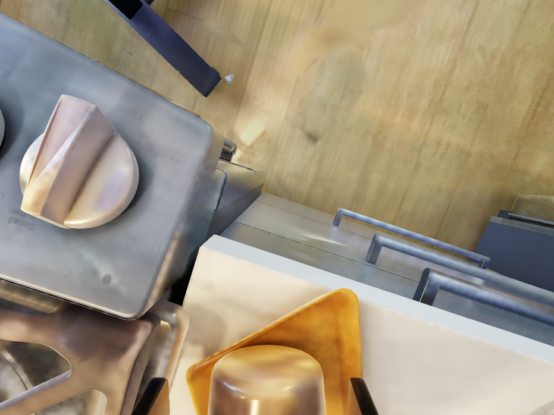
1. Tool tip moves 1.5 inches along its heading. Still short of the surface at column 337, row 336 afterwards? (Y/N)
N
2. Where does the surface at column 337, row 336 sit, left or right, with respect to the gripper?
right
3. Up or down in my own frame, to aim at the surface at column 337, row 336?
up
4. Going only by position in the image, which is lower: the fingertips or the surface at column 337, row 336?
the fingertips
